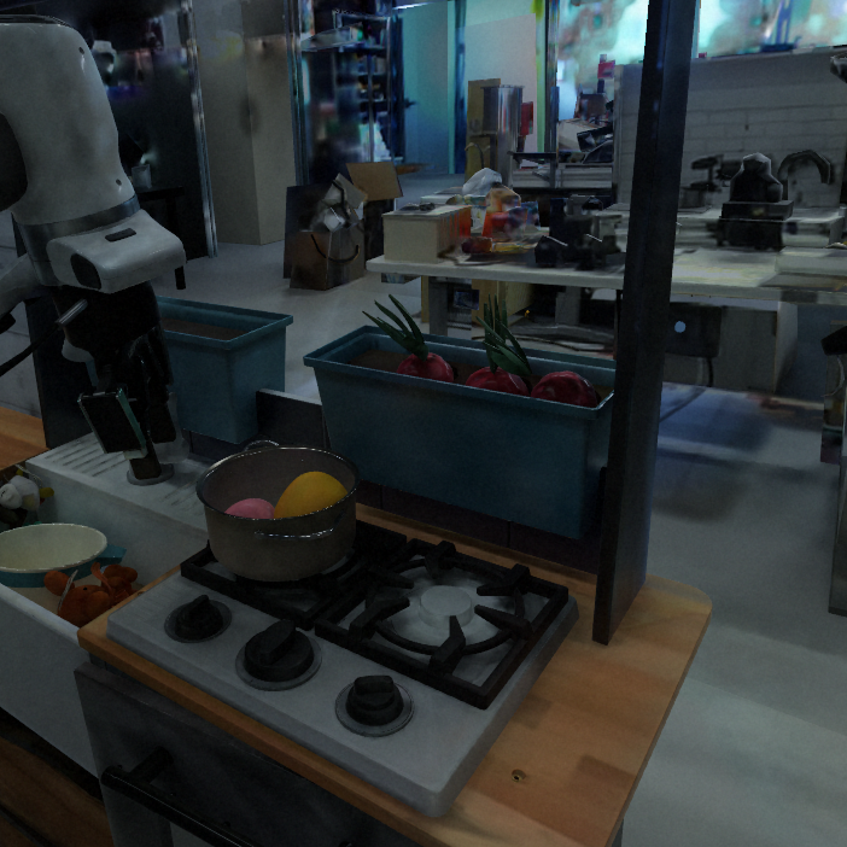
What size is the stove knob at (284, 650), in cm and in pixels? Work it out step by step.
Physical span ≈ 4.7 cm
Edges: (248, 673), (306, 637)
Span in the image = sqrt((306 - 248)^2 + (673 - 637)^2) = 68 px
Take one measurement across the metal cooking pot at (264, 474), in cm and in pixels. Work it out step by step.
Physical span ≈ 11.6 cm
Edges: (204, 505), (355, 518)
Span in the image = sqrt((355 - 204)^2 + (518 - 505)^2) = 152 px
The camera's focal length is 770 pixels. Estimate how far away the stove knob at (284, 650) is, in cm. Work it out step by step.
Distance from the camera = focal length * physical span / span in the image = 770 * 4.7 / 68 = 53.2 cm
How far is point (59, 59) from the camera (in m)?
0.494
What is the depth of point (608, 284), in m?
1.584
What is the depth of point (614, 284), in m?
1.577
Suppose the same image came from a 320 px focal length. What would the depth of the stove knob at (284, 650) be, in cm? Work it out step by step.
Distance from the camera = focal length * physical span / span in the image = 320 * 4.7 / 68 = 22.1 cm
